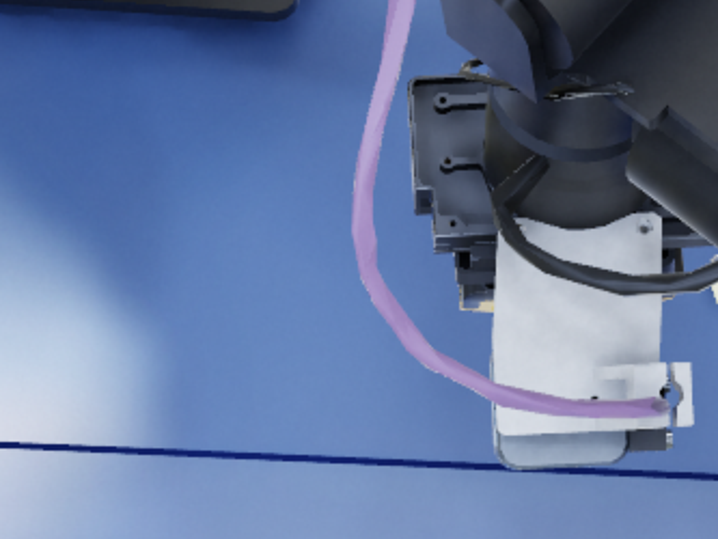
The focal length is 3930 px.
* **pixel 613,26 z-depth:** 1.1 m
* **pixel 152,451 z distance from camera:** 1.5 m
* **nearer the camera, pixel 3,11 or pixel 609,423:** Pixel 609,423
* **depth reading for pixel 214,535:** 1.5 m
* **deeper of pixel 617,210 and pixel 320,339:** Pixel 320,339
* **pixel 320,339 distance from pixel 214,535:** 0.1 m
